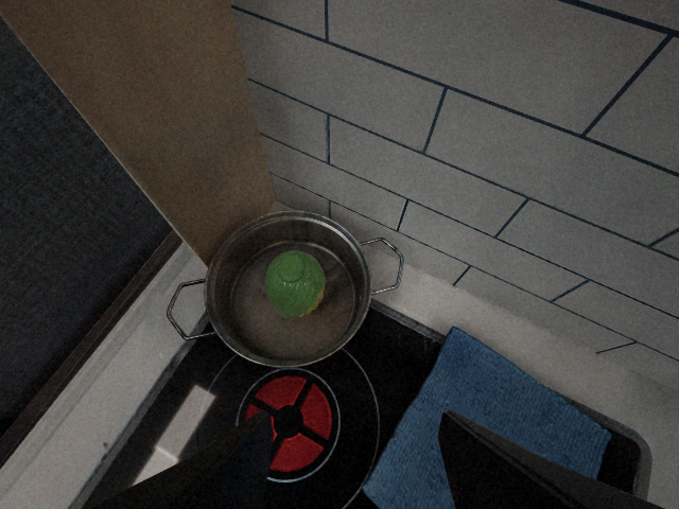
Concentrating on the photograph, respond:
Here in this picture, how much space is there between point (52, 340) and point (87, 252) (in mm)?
81

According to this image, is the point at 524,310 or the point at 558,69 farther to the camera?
the point at 524,310

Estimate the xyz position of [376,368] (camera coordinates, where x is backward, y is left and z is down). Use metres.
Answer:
(-0.234, -0.023, 0.071)

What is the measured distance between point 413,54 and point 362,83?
0.089ft

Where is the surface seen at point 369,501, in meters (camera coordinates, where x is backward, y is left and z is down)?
(-0.205, -0.017, 0.135)

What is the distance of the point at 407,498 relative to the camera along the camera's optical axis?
0.648ft

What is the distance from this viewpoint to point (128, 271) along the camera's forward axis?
359mm

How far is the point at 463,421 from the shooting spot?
8.8cm

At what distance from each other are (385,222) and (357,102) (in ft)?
0.290

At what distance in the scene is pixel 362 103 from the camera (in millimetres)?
163

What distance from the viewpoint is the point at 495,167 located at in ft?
0.514

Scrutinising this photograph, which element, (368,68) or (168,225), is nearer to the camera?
(368,68)

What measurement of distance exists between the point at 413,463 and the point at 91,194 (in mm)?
289

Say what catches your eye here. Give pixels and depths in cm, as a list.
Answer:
- silver metal pot (248, 261): 26.1 cm

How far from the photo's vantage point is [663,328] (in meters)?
0.191

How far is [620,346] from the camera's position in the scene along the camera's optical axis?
0.736 ft

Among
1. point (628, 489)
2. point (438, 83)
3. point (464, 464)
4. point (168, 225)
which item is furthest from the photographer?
point (168, 225)

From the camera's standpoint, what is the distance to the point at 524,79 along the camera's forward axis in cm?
12.1
